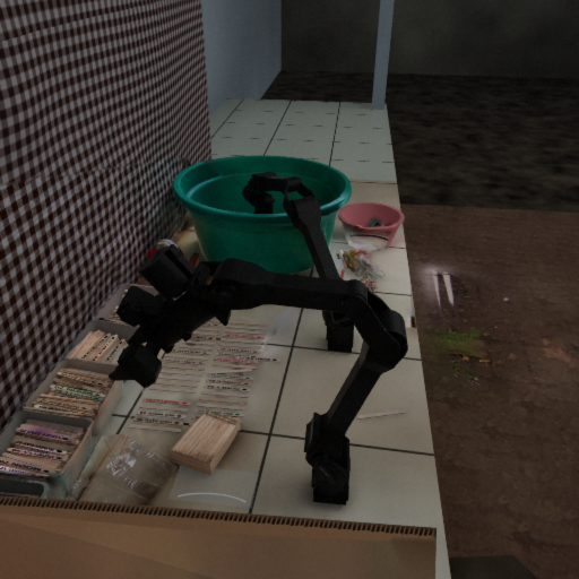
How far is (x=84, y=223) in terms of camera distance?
1285 millimetres

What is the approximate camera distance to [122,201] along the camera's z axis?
4.827ft

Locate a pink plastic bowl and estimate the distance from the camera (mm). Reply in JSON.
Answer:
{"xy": [381, 224], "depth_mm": 1999}

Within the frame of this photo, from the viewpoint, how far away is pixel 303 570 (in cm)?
66.9

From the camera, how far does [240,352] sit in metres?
1.41

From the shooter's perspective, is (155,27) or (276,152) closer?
(155,27)

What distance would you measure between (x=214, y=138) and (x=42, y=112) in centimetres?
200.9

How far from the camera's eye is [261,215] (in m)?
1.54

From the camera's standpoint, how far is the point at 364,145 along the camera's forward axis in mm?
2935

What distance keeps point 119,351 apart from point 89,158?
0.46 m

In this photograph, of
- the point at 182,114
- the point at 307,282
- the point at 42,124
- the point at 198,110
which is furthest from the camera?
the point at 198,110

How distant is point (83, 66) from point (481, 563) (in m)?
1.42

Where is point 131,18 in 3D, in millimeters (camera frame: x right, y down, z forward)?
(-407, -700, 1434)

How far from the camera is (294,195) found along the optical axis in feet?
6.74

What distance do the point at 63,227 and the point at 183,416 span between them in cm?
48.5

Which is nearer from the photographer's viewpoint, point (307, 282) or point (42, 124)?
point (307, 282)

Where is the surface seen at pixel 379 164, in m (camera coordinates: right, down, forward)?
(0.433, -0.601, 2.671)

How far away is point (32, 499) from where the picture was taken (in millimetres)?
701
